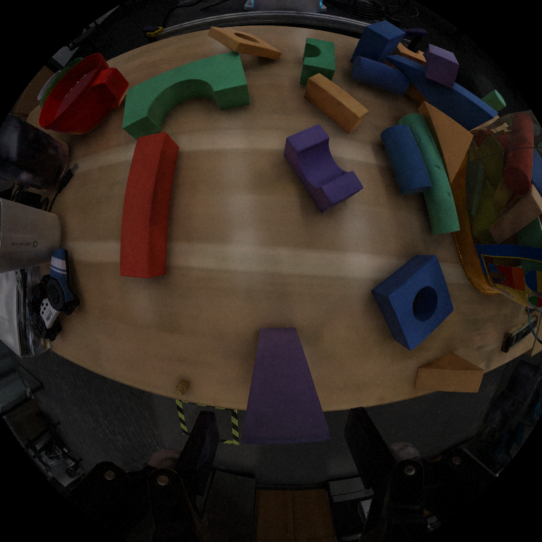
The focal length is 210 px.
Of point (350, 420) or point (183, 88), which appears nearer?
point (350, 420)

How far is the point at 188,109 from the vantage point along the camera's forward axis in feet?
0.644

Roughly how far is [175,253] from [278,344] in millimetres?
141

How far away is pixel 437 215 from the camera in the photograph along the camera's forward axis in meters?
0.183

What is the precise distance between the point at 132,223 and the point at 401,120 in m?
0.326

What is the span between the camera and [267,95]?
0.643ft

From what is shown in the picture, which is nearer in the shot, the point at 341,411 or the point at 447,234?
the point at 447,234

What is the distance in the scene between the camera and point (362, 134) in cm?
20.0

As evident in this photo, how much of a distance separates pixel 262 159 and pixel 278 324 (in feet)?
0.580

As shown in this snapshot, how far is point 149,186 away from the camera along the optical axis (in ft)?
0.547

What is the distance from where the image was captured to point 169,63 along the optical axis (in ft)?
0.614

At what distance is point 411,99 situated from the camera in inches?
7.61

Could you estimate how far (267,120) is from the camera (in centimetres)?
19.9

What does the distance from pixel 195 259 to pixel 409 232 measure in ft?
0.801

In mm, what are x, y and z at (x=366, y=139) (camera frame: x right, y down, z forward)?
(114, -158, 200)

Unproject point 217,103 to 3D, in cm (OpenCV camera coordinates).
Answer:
(-6.6, -20.4, 19.4)

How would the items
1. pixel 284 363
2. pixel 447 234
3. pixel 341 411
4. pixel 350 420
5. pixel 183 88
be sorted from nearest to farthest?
1. pixel 350 420
2. pixel 284 363
3. pixel 183 88
4. pixel 447 234
5. pixel 341 411
